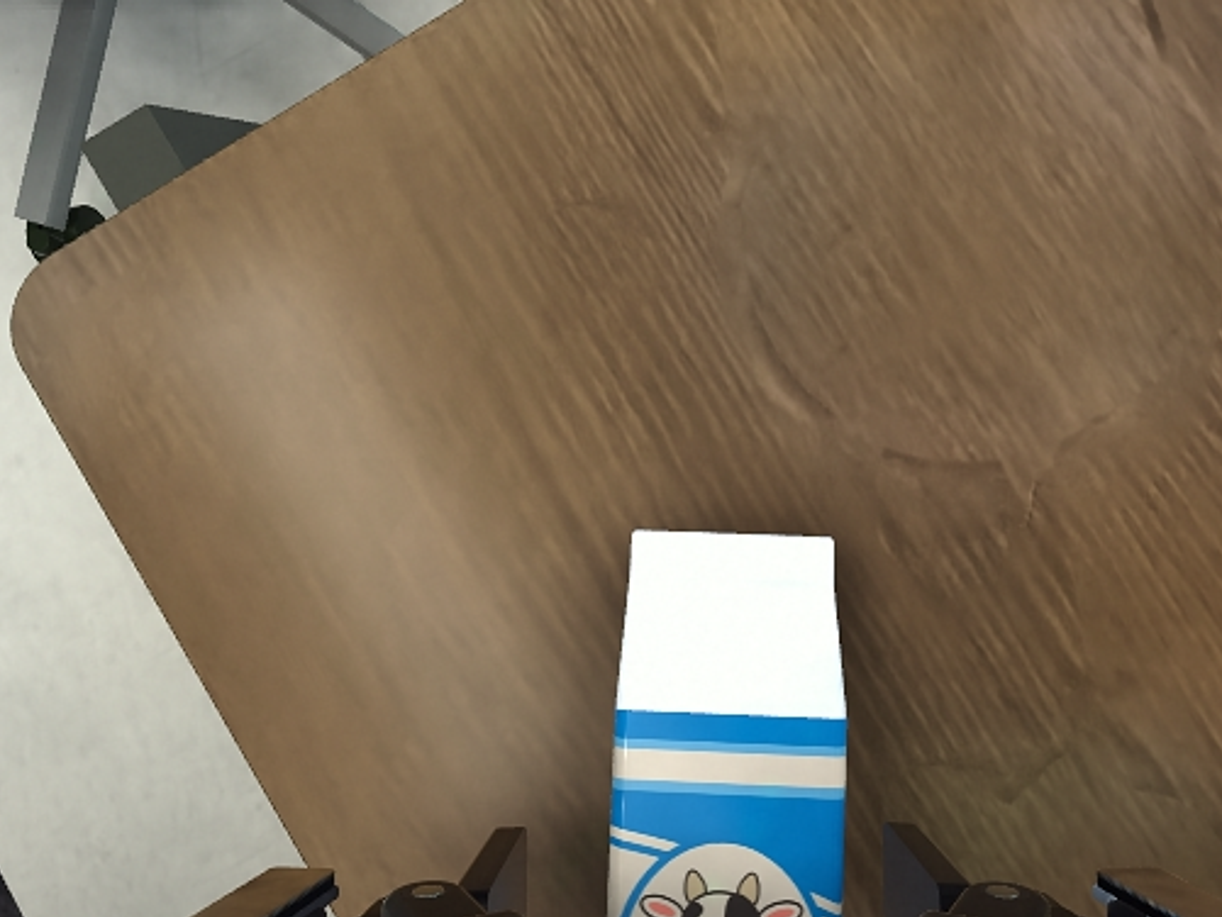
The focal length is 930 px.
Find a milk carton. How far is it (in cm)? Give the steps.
Pixel: (713, 776)
Edges: (614, 745), (845, 754)
Size in pixels = sqrt((845 - 614)**2 + (754 - 745)**2) = 231 px
Real size ~ 3.8 cm
Depth = focal length * real size / size in pixels = 930 * 3.8 / 231 = 15.3 cm
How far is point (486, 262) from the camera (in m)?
0.20
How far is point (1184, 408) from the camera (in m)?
0.20
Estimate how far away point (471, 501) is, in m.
0.20
